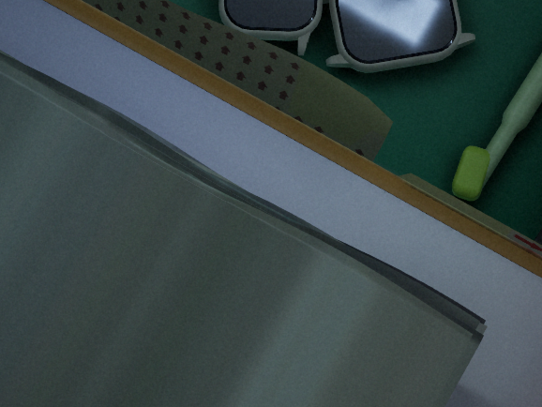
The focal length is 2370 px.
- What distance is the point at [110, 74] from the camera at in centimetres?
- 65.0 cm
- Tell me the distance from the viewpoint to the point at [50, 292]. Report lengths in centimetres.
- 54.0 cm
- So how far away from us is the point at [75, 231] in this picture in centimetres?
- 54.3 cm
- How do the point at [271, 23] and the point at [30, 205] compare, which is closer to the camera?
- the point at [30, 205]
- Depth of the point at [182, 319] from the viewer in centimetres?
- 53.9 cm
